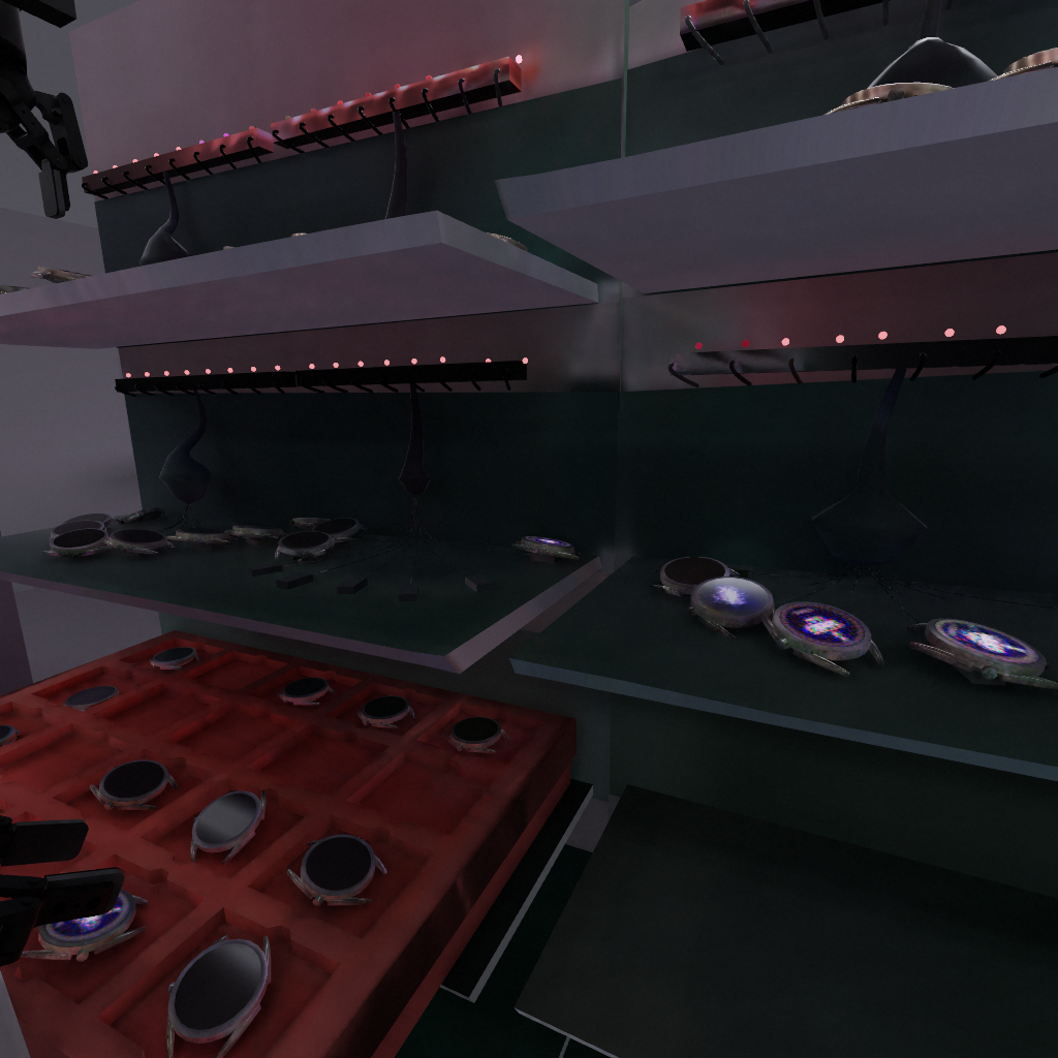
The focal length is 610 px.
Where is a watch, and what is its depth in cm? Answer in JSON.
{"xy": [311, 547], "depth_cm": 53.5}
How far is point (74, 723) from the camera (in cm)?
57.7
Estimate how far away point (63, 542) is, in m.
0.570
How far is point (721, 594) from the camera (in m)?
0.363
